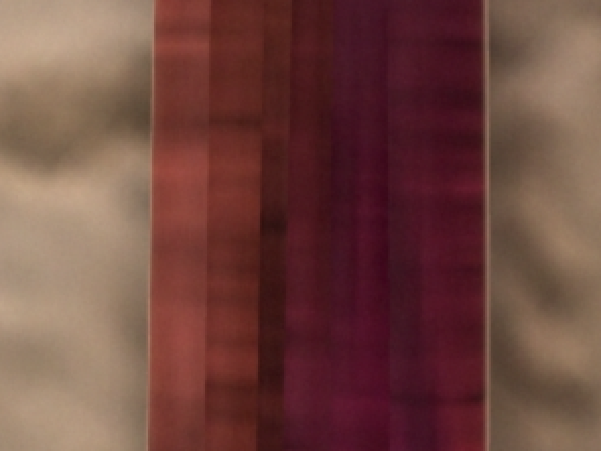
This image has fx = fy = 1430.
Seen from the camera, the spot at pixel column 445, row 293 lies at a depth of 15cm.
The spot at pixel column 429, row 285 appears at a camera distance of 15cm.
Measured from the camera, the spot at pixel column 240, row 149 is 16cm away.
The spot at pixel column 321, row 43 is at a depth of 15cm.
A straight line from the spot at pixel column 405, row 397 to the spot at pixel column 262, row 129 would be 3cm long.
